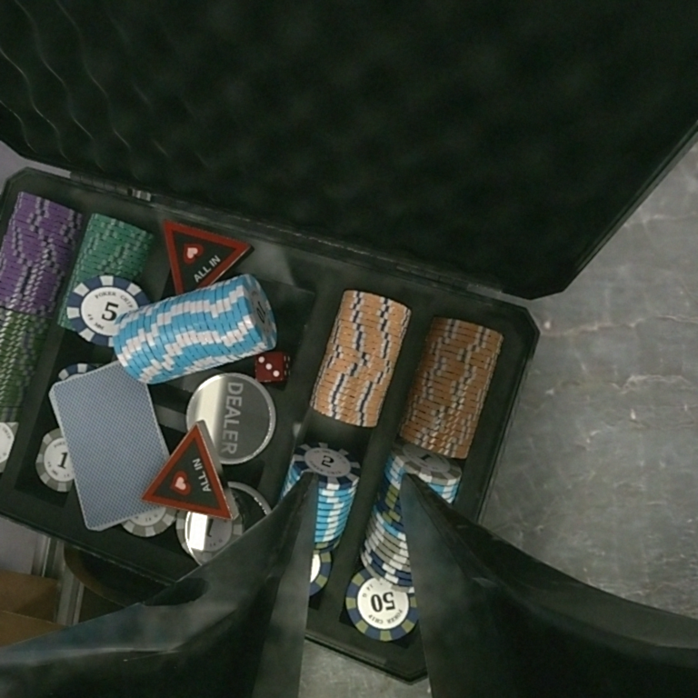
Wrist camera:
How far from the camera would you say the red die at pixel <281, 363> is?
Around 18.0 centimetres

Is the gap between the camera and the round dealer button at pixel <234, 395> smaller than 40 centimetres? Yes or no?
Yes

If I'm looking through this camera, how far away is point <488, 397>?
Around 17.4 centimetres

